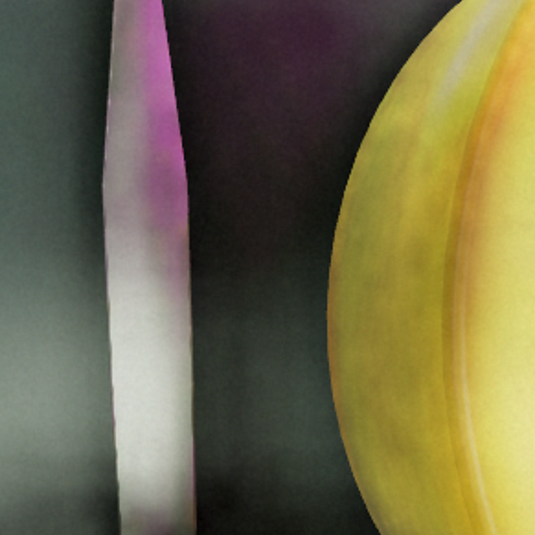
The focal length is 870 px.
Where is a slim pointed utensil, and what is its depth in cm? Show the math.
Location: (159, 278)
Edges: (108, 342), (193, 338)
Span in the image = sqrt((193 - 108)^2 + (342 - 338)^2) = 85 px
Real span ≈ 1.1 cm
Distance from the camera = focal length * real span / span in the image = 870 * 1.1 / 85 = 11.3 cm
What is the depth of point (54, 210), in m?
0.12
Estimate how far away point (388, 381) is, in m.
0.09
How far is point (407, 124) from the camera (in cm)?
9.7
